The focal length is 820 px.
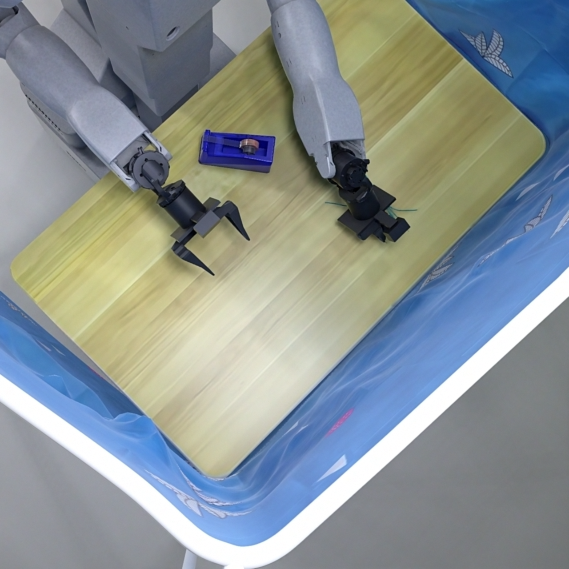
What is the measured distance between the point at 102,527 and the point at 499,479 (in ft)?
3.711

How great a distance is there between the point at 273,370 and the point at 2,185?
1.184 m

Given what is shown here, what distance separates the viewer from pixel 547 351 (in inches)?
95.81

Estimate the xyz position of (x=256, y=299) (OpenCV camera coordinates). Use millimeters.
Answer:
(-56, 30, 1643)

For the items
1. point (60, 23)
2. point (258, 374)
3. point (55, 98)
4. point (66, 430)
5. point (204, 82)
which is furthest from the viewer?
point (204, 82)

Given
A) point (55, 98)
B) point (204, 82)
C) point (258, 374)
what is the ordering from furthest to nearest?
1. point (204, 82)
2. point (258, 374)
3. point (55, 98)

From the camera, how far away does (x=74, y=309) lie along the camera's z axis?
1.612 meters

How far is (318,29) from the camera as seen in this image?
149.4 centimetres

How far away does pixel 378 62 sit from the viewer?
5.681ft

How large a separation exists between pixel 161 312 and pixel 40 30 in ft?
1.848

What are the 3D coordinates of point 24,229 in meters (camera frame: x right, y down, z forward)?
(-0.748, -0.159, 2.364)

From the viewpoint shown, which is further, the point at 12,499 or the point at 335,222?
the point at 12,499

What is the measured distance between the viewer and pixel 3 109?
240.8cm

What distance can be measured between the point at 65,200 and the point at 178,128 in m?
0.825

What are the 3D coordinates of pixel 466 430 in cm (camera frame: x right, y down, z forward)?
(52.6, 42.3, 238.3)

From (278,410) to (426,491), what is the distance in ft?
2.993

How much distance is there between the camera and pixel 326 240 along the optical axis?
65.76 inches

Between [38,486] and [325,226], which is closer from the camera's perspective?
[325,226]

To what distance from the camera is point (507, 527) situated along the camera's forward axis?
92.67 inches

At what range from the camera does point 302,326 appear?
164.2cm

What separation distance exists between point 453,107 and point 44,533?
1.553 meters

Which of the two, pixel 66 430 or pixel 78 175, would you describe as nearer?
pixel 66 430

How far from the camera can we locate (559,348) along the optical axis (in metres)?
2.438
